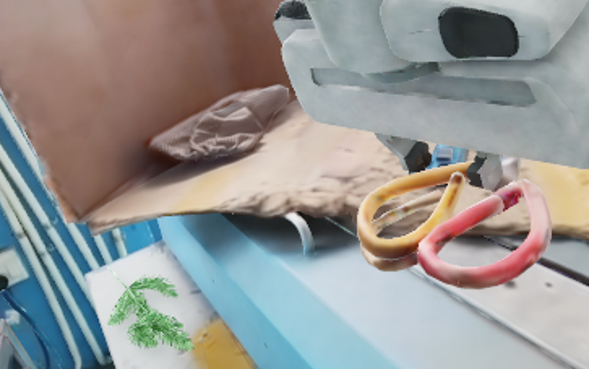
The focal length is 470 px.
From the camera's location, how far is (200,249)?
53.1cm

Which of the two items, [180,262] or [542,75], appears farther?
[180,262]

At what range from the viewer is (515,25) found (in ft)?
0.599

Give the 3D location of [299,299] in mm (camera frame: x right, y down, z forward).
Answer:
(4, 92, 371)

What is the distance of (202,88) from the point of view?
60.7 cm

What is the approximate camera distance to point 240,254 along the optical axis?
1.495 ft

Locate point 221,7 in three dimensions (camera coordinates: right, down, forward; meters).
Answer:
(-0.095, -0.229, 0.619)

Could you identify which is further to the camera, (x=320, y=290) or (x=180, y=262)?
(x=180, y=262)

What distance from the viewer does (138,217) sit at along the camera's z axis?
481 millimetres

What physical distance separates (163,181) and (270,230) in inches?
6.59

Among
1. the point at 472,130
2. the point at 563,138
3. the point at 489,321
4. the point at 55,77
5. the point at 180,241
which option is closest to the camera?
the point at 563,138

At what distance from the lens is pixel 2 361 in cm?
85.7

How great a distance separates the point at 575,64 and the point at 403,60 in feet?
0.230

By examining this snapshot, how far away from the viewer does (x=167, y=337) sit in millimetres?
488

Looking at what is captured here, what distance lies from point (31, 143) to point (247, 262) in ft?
0.810

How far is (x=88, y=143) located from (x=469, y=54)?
423mm

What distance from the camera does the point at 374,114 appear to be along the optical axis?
304 millimetres
